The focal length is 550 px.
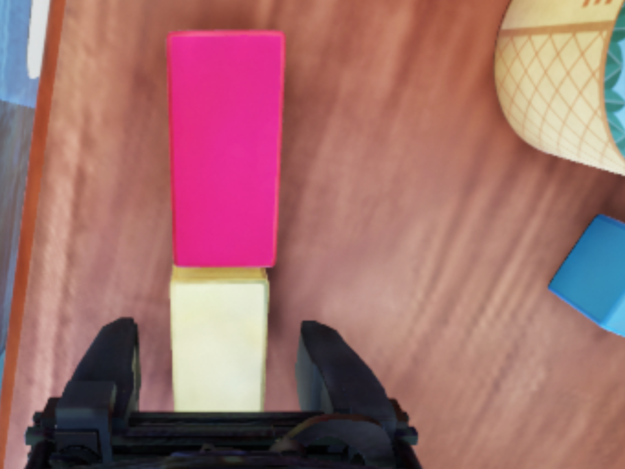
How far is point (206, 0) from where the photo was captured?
0.16 meters

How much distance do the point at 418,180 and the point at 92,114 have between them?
10.4cm

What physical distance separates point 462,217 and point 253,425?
0.10 m

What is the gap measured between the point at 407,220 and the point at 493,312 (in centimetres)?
4.8

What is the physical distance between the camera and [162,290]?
181 mm

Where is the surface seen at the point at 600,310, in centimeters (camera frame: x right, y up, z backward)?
(8.3, -2.4, -18.2)

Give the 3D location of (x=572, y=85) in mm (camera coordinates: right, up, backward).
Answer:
(58, 34, -145)

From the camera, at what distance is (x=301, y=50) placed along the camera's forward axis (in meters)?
0.17

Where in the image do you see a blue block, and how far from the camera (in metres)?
[614, 284], 0.181 metres

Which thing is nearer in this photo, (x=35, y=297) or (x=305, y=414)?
(x=305, y=414)

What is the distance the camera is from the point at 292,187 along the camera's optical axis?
179 mm

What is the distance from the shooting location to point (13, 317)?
17.7 centimetres

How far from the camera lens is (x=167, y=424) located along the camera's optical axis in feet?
0.45

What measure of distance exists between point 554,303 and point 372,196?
7.7 centimetres

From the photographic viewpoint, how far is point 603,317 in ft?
0.59

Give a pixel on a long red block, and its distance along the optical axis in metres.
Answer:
(211, 229), 0.148 metres

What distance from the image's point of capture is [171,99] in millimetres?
136
